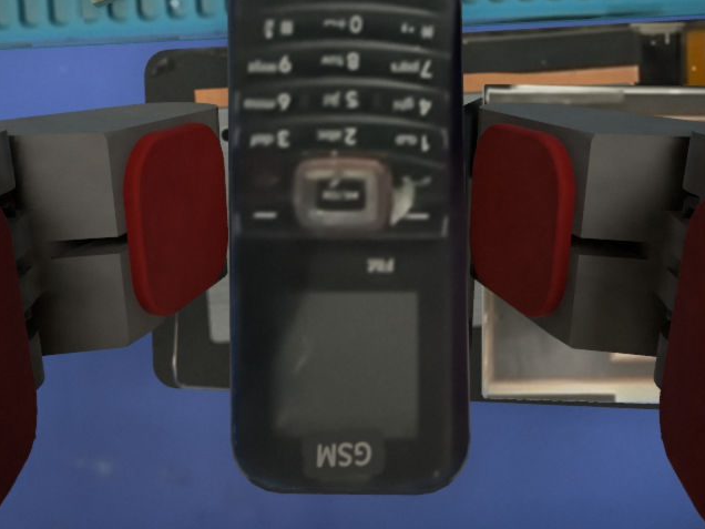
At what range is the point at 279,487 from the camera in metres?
0.143

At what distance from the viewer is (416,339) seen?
0.467 ft

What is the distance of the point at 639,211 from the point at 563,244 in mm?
12

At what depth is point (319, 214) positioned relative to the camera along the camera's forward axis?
0.141 meters

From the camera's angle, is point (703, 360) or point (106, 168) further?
point (106, 168)

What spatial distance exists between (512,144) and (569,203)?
0.056 feet

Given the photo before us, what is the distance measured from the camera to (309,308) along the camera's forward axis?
0.142 meters

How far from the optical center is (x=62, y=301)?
107 mm

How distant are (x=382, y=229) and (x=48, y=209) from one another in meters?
0.064

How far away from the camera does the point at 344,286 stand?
0.464ft

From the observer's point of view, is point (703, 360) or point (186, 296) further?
point (186, 296)

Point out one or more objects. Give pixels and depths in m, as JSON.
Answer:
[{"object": "black keypad mobile phone", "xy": [387, 326], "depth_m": 0.142}]

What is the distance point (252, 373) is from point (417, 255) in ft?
0.135

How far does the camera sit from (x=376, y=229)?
0.141 meters

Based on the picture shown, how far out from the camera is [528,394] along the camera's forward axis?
17.0 centimetres

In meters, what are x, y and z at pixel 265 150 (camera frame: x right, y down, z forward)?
(-0.017, -0.023, 0.140)

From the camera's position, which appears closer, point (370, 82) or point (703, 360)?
point (703, 360)

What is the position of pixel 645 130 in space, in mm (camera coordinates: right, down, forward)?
(44, -20, 104)
